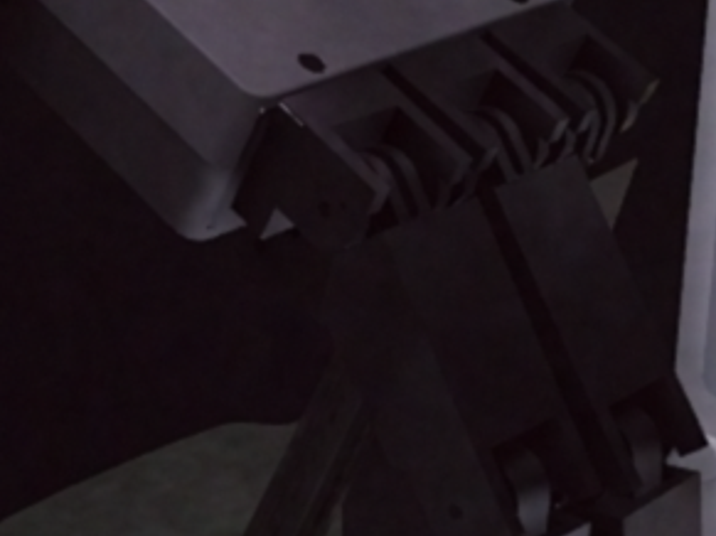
what depth is the spot at pixel (567, 357) at
A: 155.9 cm
B: 304.4 cm
C: 79.8 cm
D: 40.9 cm
D
what depth is the spot at pixel (389, 239) at
A: 105.0 cm
B: 172.6 cm
C: 38.8 cm
D: 63.8 cm
C
what depth is the spot at pixel (503, 488) at
A: 170.1 cm
B: 81.2 cm
C: 38.8 cm
C
